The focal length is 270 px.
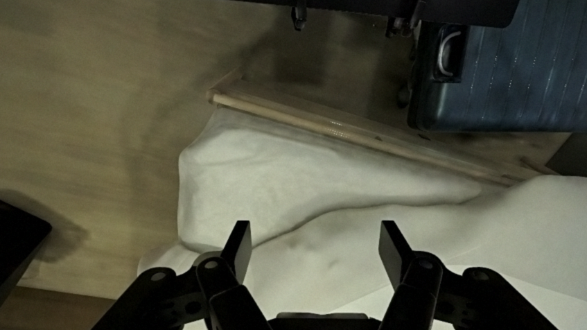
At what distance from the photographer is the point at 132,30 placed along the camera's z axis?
3.939 feet

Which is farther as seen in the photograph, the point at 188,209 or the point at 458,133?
the point at 458,133

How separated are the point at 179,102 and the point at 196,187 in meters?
0.714

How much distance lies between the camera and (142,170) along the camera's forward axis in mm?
1492

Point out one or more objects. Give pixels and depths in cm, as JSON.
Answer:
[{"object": "blue suitcase", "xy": [527, 56], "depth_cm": 91.5}]

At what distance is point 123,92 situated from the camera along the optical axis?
51.67 inches

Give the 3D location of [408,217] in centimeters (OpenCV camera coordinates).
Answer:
(32.5, 14.8, 75.4)

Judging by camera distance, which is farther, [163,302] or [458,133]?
[458,133]

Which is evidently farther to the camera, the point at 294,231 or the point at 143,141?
the point at 143,141

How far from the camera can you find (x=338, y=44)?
1227 millimetres

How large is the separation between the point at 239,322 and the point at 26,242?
2.035 m

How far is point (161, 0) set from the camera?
115.3 cm

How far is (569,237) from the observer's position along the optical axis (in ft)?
2.514

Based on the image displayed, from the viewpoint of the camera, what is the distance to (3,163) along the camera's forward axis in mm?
1467

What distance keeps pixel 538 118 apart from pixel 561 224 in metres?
0.420

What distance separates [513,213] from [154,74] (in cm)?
144.2

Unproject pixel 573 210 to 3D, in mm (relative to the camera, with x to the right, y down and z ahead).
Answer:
(798, 129, 741)

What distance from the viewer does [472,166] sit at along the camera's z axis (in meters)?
0.979
